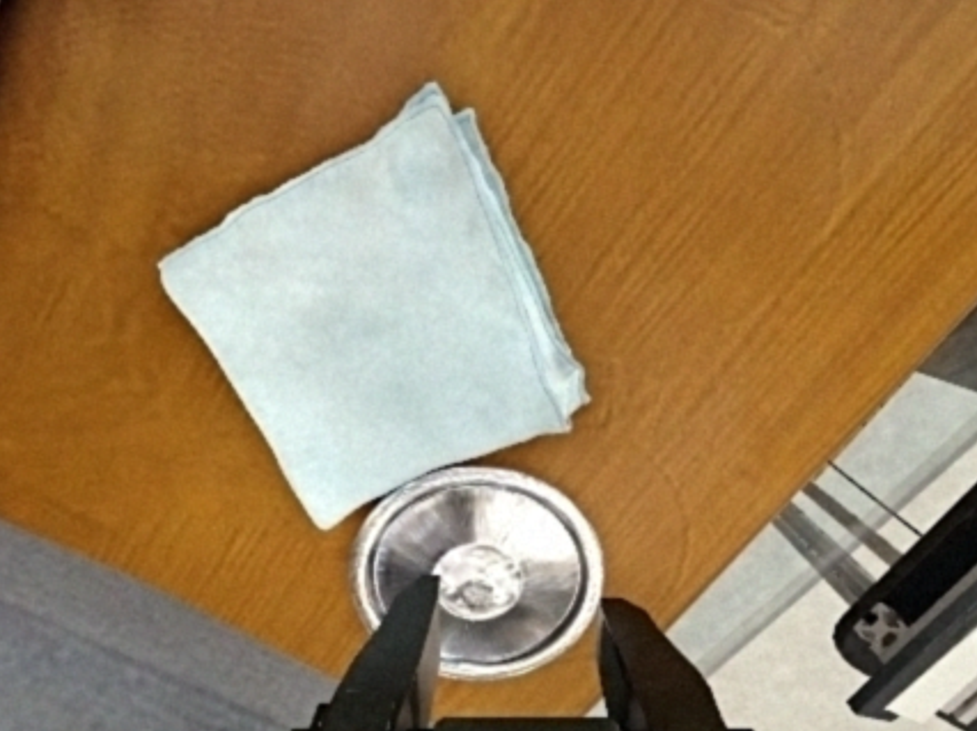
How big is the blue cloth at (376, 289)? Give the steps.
Actual size ≈ 10.3 cm
Edges: (303, 174), (482, 455)
Size in the image = √((482 - 303)² + (455 - 174)²) = 333 px
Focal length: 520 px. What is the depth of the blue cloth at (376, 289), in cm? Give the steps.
Distance from the camera = focal length · actual size / size in the image = 520 · 10.3 / 333 = 16.1 cm
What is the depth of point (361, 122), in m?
0.156
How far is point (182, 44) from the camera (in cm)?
14.9
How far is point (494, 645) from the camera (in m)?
0.216
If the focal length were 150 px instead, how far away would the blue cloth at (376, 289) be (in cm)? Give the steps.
Distance from the camera = focal length · actual size / size in the image = 150 · 10.3 / 333 = 4.6 cm
